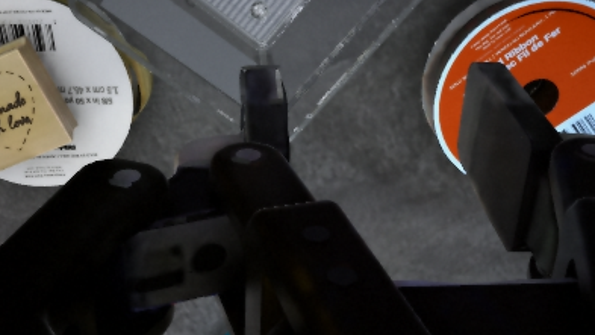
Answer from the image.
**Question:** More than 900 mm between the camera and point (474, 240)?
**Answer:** no

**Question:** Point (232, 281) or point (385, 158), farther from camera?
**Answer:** point (385, 158)

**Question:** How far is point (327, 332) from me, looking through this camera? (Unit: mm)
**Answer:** roughly 83 mm

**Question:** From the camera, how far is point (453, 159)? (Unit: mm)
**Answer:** roughly 414 mm

